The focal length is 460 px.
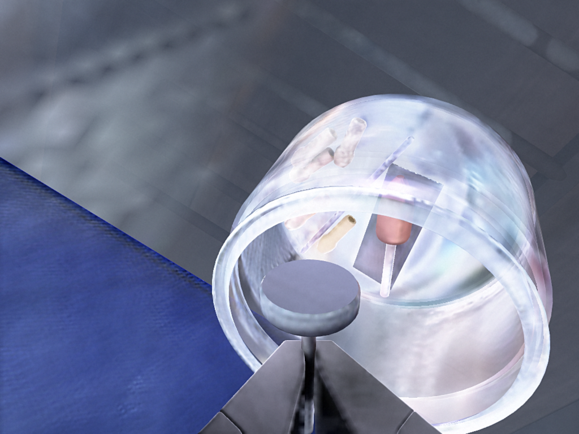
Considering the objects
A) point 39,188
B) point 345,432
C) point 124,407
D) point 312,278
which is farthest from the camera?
point 39,188

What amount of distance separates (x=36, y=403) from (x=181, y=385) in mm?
42

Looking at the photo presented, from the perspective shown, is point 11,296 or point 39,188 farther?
point 39,188

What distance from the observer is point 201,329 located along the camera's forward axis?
168mm

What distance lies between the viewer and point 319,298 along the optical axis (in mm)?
83

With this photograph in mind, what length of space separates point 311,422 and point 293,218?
6.1cm

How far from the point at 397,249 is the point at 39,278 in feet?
0.389

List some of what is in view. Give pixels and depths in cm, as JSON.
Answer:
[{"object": "small beige tube", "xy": [345, 226], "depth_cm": 13.8}]

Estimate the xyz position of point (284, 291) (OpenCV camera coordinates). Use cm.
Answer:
(-0.1, 1.4, 8.5)

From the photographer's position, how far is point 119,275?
16.9 cm

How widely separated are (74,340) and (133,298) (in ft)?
0.081

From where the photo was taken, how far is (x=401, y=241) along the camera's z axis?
129 millimetres

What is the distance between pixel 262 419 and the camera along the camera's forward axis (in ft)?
0.212

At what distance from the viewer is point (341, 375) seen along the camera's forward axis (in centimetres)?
8.0

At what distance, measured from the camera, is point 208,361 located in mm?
160

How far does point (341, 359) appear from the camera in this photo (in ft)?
0.287

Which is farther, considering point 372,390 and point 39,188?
point 39,188

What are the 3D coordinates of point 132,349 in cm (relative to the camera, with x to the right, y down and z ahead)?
(-5.2, 4.4, 15.2)
